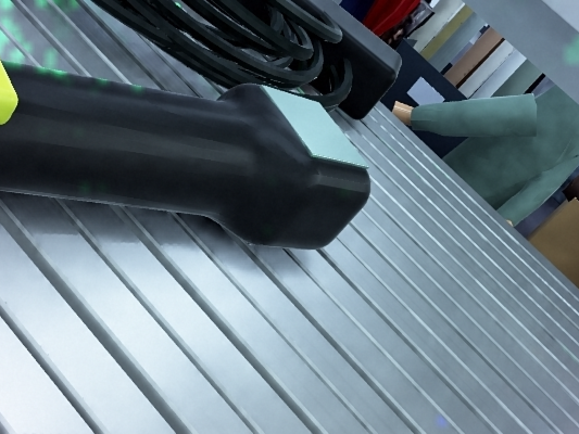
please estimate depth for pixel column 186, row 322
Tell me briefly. Around 208 mm.
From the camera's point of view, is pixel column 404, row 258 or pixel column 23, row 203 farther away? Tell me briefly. That would be pixel column 404, row 258.
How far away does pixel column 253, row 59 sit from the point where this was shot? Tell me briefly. Pixel column 253, row 59 sits about 323 mm away.
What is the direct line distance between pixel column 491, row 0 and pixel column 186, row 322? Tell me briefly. Roughly 406 mm in a straight line.
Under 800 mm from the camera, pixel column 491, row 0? yes
